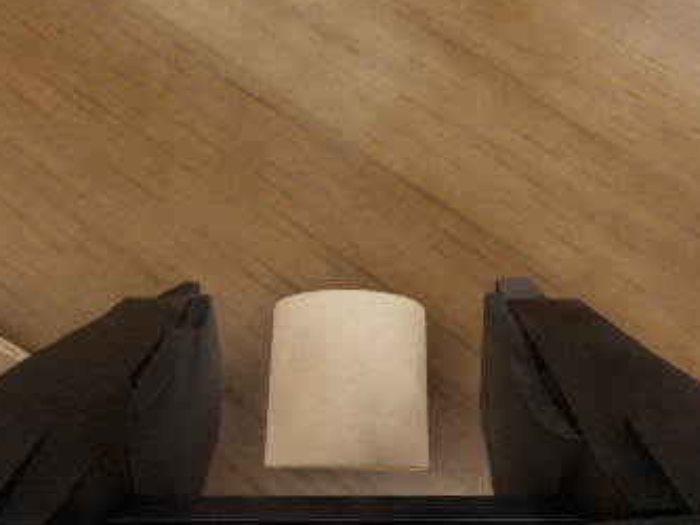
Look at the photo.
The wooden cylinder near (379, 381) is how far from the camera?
About 10.5 centimetres.
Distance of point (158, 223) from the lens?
About 14.6 centimetres.
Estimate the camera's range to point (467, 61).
About 16.0 centimetres.
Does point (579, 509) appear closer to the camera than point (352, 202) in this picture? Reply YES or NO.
YES.
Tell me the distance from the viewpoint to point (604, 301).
About 13.9 centimetres.
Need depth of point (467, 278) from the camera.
About 14.1 centimetres.
